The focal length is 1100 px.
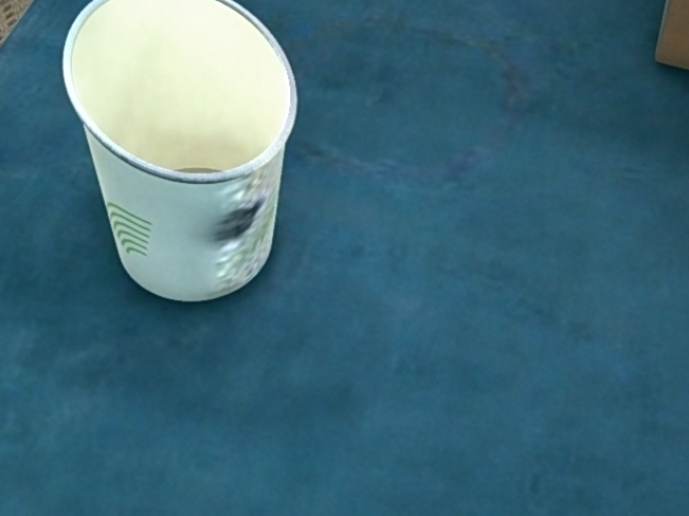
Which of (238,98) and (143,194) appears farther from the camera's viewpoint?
(238,98)

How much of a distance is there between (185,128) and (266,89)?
0.155 feet

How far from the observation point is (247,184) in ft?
1.002

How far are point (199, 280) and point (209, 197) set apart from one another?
0.177ft

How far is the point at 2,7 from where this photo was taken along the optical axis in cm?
126.6

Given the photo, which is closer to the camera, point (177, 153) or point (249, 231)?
point (249, 231)

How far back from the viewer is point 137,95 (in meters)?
0.358

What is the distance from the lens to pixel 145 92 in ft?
1.178

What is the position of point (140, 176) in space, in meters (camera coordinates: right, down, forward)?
(-0.056, -0.022, 0.300)

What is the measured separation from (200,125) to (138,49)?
0.127 feet

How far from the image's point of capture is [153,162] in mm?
381

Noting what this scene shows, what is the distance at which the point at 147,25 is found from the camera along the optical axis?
0.342 metres

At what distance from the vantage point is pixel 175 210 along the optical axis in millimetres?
310

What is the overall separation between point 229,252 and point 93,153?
0.167 feet

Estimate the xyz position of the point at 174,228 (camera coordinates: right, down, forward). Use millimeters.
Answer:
(-50, -9, 320)

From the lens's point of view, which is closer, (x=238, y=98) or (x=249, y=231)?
(x=249, y=231)

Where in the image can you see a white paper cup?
(195, 95)

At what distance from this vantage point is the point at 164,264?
34.3cm
